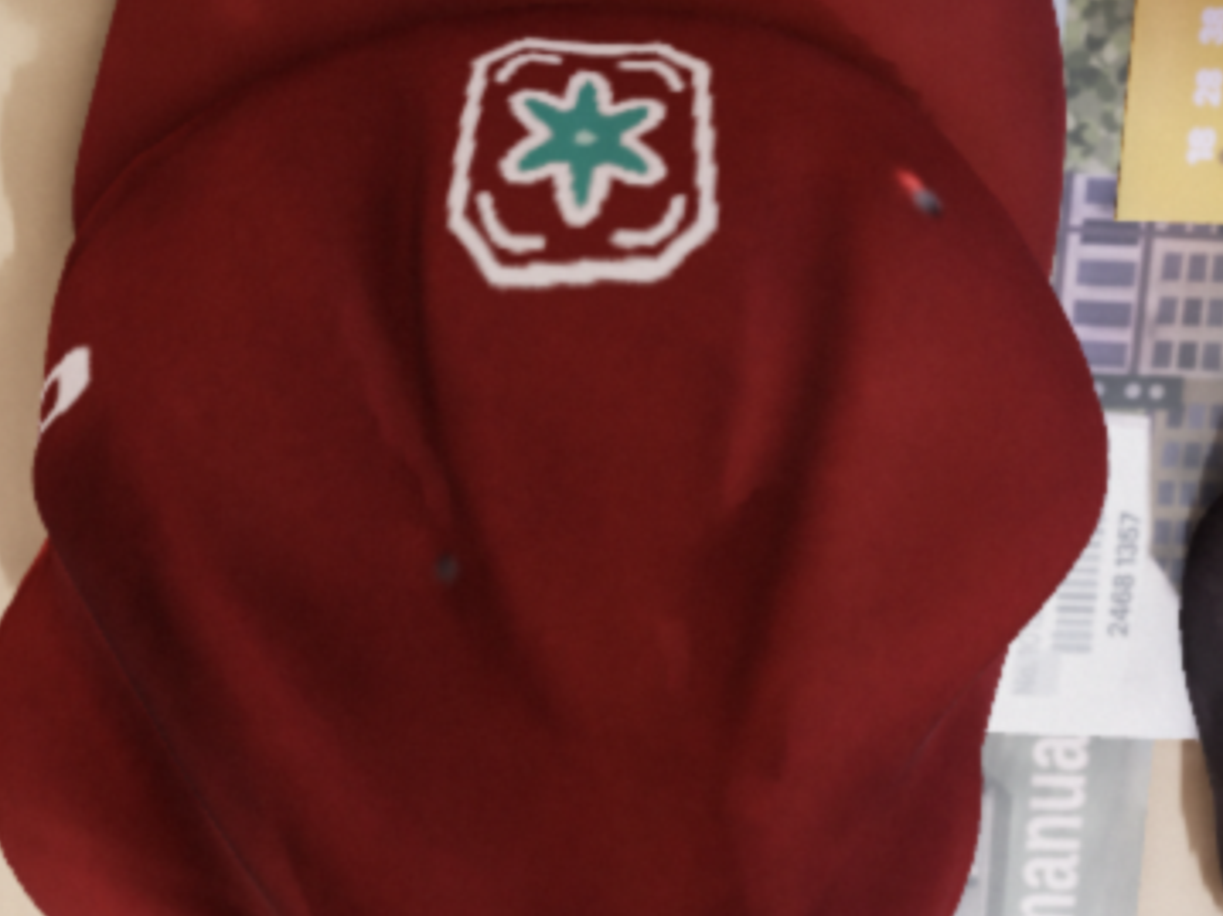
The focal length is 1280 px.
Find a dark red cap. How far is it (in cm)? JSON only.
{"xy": [373, 696], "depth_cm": 17.8}
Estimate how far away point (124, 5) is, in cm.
24.8
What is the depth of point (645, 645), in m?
0.173
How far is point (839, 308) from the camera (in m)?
0.176
